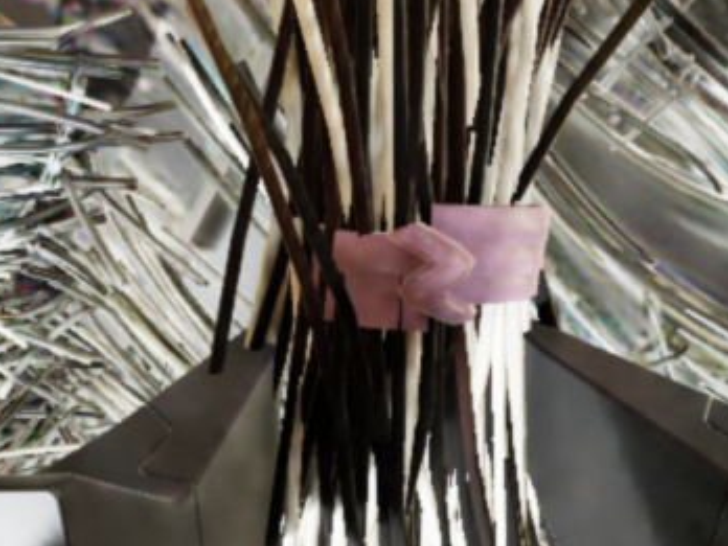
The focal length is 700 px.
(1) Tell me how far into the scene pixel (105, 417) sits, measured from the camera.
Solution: about 17.5 cm
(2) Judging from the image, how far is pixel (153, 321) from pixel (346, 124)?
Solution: about 9.1 cm
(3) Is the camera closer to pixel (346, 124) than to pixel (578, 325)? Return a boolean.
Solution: true
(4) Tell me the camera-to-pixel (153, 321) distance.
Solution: about 15.4 cm
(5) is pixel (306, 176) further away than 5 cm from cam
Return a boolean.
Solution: true
